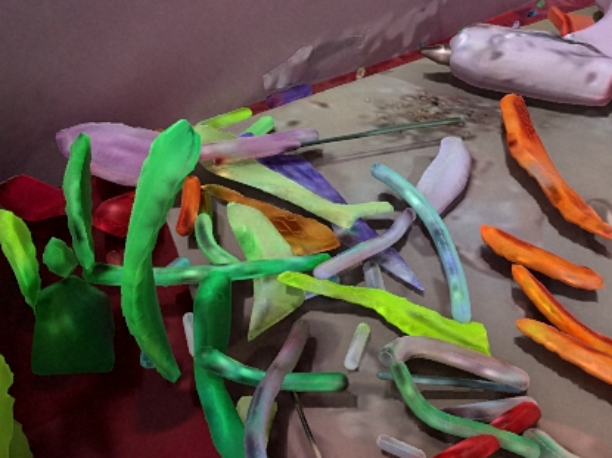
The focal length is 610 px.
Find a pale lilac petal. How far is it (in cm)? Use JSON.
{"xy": [454, 165], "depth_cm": 26.1}
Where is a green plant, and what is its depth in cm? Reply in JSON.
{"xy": [74, 332], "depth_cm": 19.1}
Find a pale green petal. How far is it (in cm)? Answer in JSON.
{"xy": [289, 192], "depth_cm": 25.4}
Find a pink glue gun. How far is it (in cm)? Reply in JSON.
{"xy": [590, 59], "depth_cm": 28.3}
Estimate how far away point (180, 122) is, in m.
0.123
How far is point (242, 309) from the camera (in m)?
0.231
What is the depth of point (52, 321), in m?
0.186
